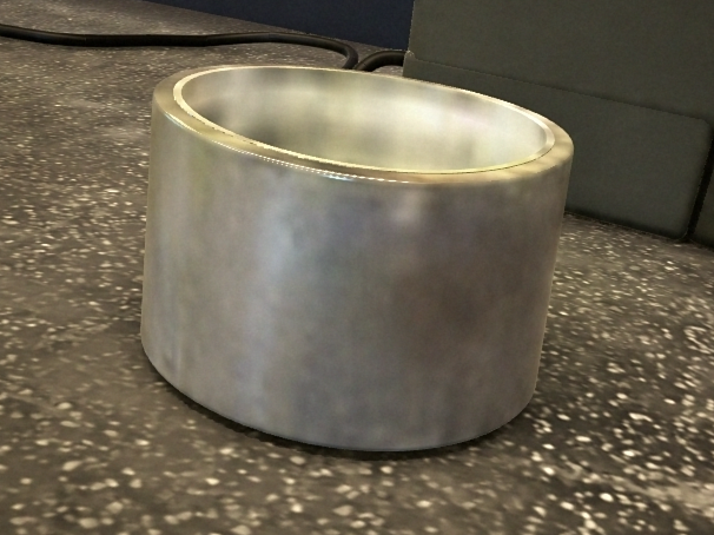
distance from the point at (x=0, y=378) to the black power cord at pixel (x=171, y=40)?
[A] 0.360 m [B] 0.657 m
A
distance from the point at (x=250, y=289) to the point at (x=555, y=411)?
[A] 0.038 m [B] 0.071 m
B
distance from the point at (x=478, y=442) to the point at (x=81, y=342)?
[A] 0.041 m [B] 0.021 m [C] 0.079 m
C
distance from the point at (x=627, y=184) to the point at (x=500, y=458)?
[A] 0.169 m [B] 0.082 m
A
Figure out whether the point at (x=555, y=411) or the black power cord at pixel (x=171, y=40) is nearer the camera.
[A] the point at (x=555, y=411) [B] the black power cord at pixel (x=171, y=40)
A
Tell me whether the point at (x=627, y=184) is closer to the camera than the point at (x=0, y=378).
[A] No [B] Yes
A
